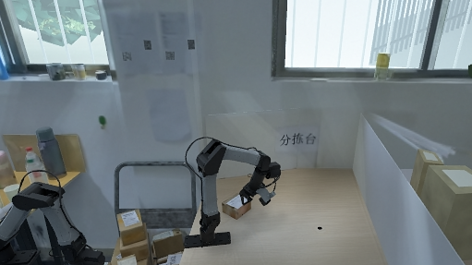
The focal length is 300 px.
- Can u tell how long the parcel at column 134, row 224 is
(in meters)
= 0.18
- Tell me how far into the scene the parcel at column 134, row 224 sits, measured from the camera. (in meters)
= 1.59
